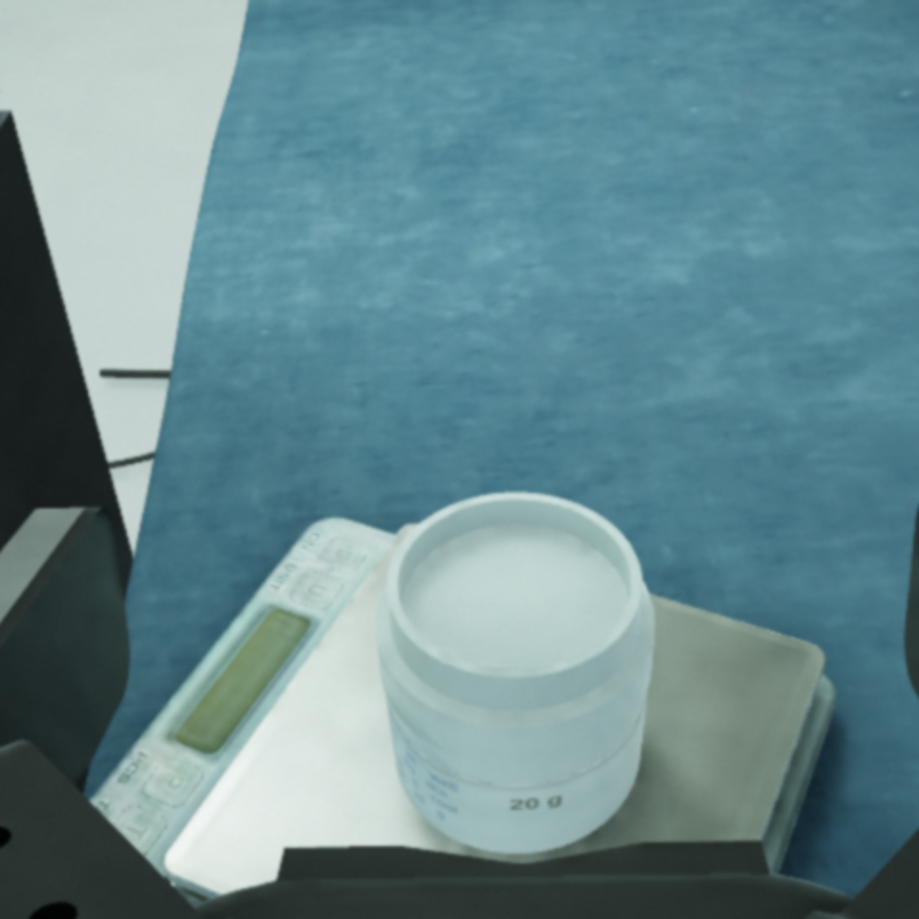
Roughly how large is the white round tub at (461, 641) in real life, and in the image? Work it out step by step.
Physical span ≈ 6.5 cm
Edge pixels: (515, 493), (515, 853)
Span in pixels = 853 - 493 = 360 px
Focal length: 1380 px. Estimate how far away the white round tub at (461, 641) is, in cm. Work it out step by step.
Distance = focal length · physical span / span in pixels = 1380 · 6.5 / 360 = 24.9 cm
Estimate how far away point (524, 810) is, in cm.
24.1
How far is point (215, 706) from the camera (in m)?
0.289
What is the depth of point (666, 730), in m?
0.273
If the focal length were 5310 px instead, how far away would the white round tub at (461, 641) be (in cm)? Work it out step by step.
Distance = focal length · physical span / span in pixels = 5310 · 6.5 / 360 = 95.9 cm
